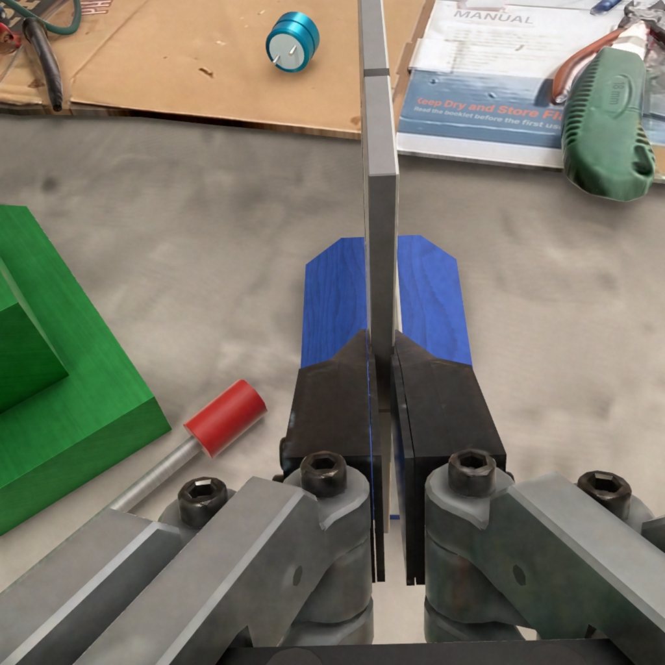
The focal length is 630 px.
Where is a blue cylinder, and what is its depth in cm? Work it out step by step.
Pixel: (286, 41)
Opposite edges: (277, 67), (307, 16)
Apparent size = sqrt((307 - 277)^2 + (67 - 16)^2) = 59 px
True size ≈ 3.2 cm
Distance = focal length * true size / apparent size = 630 * 3.2 / 59 = 34.2 cm
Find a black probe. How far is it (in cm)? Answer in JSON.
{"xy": [50, 66], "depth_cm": 37.4}
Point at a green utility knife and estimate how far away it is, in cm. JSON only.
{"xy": [593, 139], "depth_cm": 28.4}
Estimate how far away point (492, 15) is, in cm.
39.2
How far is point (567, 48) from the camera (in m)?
0.363
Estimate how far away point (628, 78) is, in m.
0.314
